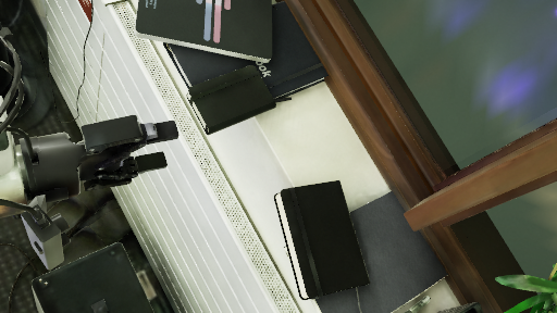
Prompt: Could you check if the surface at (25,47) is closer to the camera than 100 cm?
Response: no

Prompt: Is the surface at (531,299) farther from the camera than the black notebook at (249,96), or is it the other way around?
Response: black notebook at (249,96)

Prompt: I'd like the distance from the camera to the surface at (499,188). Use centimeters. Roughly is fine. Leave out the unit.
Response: 58

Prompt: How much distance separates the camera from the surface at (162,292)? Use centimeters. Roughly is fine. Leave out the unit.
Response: 167

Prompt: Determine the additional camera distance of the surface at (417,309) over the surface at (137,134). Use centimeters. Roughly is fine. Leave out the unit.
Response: 15

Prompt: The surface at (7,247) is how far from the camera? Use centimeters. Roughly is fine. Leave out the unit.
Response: 157

